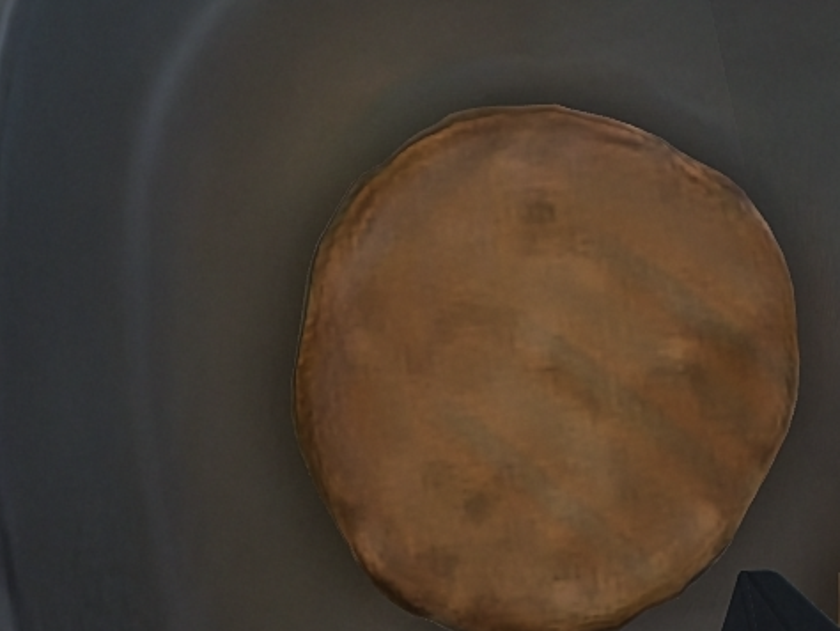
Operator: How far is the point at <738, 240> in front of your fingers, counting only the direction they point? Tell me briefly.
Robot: Around 8.6cm forward.
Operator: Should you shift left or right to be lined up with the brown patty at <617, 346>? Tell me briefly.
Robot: Going by the photo, right.
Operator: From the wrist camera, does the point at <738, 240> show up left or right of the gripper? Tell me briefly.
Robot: Looks like right.
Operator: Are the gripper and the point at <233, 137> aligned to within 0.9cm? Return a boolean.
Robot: False
